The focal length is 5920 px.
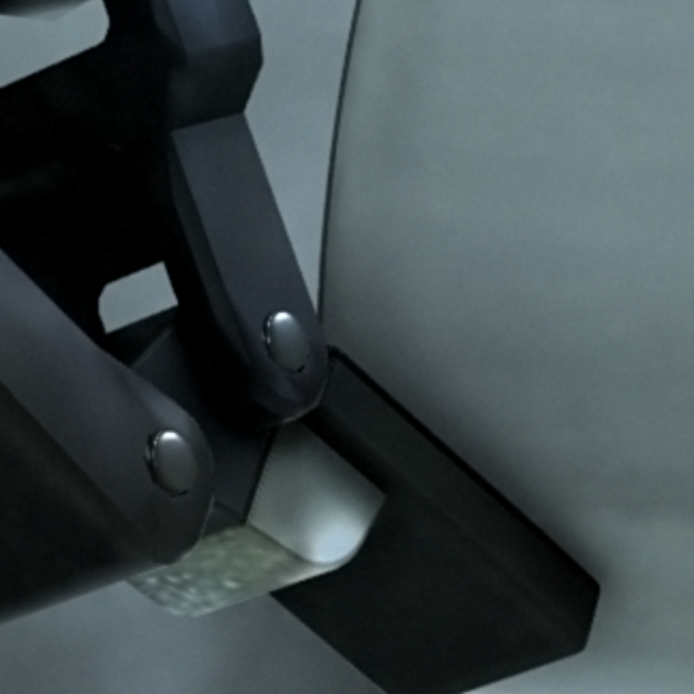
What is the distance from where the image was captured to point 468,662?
50.0 cm

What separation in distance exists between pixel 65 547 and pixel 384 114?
5.5cm

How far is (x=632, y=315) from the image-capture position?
0.49 metres

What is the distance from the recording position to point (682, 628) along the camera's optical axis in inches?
19.75

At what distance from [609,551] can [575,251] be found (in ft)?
0.09

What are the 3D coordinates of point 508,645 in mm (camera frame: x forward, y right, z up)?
(497, 14, -25)

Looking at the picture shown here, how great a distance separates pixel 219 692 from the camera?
549 millimetres

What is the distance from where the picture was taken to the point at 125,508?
17.83 inches

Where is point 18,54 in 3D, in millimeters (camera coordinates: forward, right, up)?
(650, -36, 32)

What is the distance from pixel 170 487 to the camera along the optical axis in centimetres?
45.7

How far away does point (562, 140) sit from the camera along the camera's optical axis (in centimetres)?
48.7

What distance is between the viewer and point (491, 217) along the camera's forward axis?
0.49 meters

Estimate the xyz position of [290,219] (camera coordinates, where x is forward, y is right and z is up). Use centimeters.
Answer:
(61.5, -0.6, 1.3)

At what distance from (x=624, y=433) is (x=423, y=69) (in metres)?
0.03

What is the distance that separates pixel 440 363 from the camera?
490 millimetres
